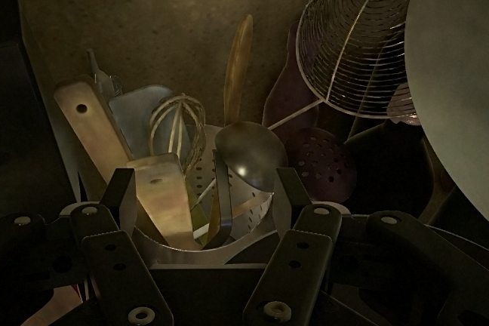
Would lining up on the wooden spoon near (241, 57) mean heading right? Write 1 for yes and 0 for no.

1

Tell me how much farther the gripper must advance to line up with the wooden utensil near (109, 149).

126 millimeters.

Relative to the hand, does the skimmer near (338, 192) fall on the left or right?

Right.

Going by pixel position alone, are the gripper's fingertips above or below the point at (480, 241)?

The gripper's fingertips appear above the point at (480, 241) in the photo.

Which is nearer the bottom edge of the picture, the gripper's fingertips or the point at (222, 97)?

The gripper's fingertips are closer to the bottom edge than the point at (222, 97).

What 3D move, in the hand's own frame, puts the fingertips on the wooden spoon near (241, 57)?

It's 28 millimeters right, 28 millimeters up and 177 millimeters forward.

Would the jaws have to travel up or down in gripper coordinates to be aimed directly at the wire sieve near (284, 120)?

To aim directly at the wire sieve near (284, 120), the end effector must shift, in its own frame, down.

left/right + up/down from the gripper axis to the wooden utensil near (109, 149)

In gripper coordinates, pointing the fingers straight at the wooden utensil near (109, 149) calls for a shift of 62 millimeters left and 25 millimeters down.

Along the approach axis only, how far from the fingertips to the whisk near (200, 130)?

161 millimeters.

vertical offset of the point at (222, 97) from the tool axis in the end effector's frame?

The gripper's vertical error to the point at (222, 97), expressed in its own frame, is 27 millimeters down.

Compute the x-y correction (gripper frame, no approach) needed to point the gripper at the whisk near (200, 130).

1 millimeter left, 23 millimeters down.

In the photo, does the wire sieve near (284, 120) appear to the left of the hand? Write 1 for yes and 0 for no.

0

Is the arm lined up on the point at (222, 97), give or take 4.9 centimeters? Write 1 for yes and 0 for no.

1

